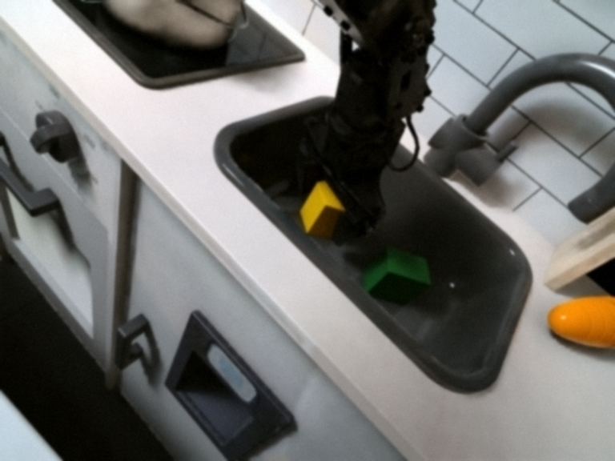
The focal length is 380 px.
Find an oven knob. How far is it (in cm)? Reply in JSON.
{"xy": [54, 134], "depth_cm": 28.0}
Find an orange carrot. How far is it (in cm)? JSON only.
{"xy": [575, 325], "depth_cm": 26.0}
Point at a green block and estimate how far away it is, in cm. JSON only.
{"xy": [412, 279], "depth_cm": 29.5}
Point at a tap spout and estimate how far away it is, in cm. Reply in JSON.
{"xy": [530, 75], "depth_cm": 28.5}
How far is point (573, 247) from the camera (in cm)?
32.5
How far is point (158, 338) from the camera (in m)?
0.38
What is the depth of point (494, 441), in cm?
20.6
